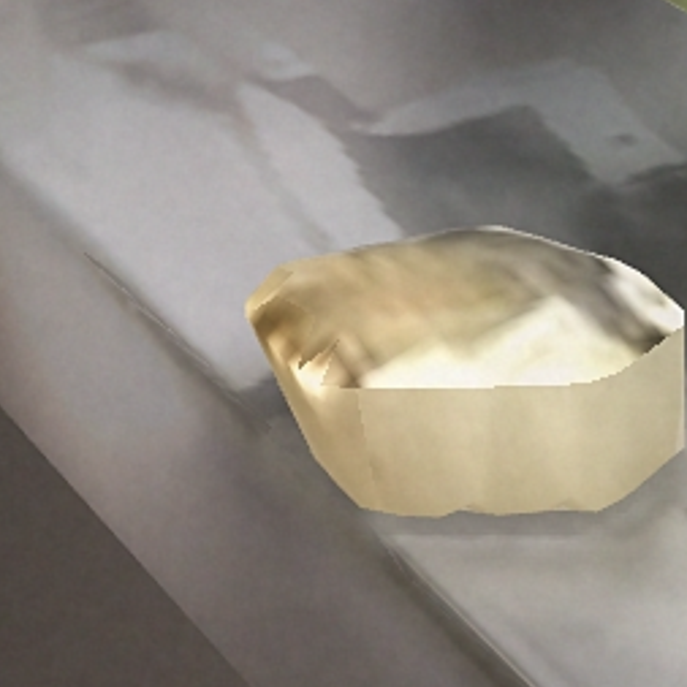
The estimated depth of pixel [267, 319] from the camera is 360 millimeters.
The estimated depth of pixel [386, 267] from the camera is 361 millimeters.
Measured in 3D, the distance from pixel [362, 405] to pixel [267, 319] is 18 millimeters.
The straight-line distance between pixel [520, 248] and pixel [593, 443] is 26 millimeters.
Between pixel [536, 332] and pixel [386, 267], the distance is 20 millimeters.
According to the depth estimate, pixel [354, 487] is 352 millimeters from the camera.
